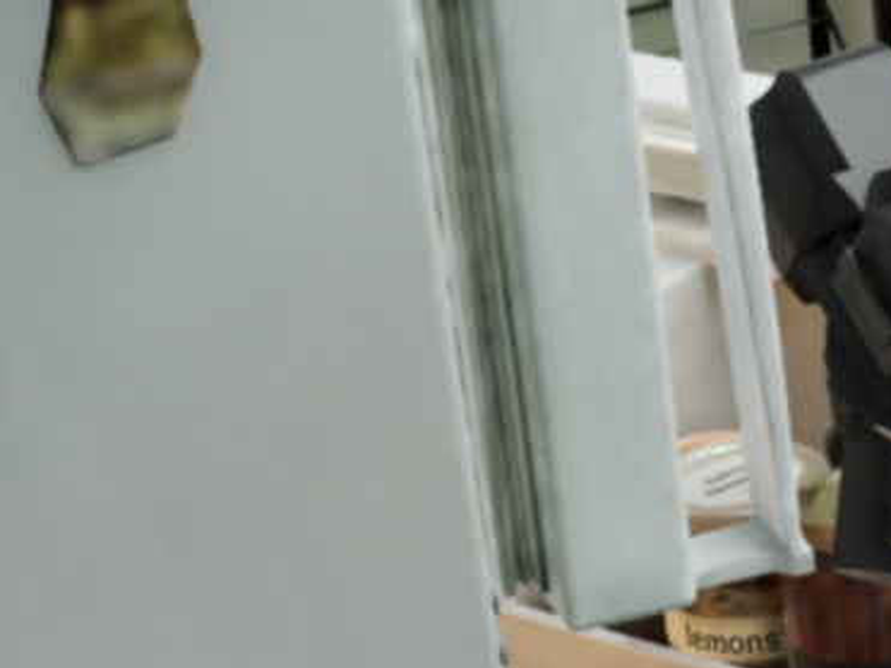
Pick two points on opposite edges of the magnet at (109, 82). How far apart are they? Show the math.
True span ~ 4.0 cm
Endpoints: (41, 82), (191, 82)
Apparent span = 191 - 41 = 150 px
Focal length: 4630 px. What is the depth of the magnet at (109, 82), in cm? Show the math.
Depth = focal length * true span / apparent span = 4630 * 4.0 / 150 = 123.5 cm
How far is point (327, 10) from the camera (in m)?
1.230
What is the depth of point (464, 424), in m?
1.291
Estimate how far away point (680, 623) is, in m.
1.684
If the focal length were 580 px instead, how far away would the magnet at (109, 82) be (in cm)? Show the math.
Depth = focal length * true span / apparent span = 580 * 4.0 / 150 = 15.5 cm
